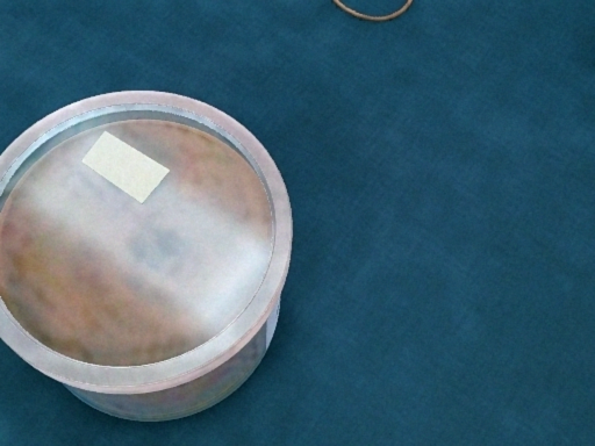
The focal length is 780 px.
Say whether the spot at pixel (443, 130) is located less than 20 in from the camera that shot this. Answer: yes
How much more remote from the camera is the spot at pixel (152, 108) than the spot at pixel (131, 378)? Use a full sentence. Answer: The extra depth of the spot at pixel (152, 108) over the spot at pixel (131, 378) is 1.3 in.
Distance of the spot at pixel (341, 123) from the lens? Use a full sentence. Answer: From the viewpoint of this photo, the spot at pixel (341, 123) is 11.5 in away.
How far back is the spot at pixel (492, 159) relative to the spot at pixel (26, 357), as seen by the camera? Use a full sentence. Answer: Measured from the camera, the spot at pixel (492, 159) sits behind the spot at pixel (26, 357) by 4.0 in.
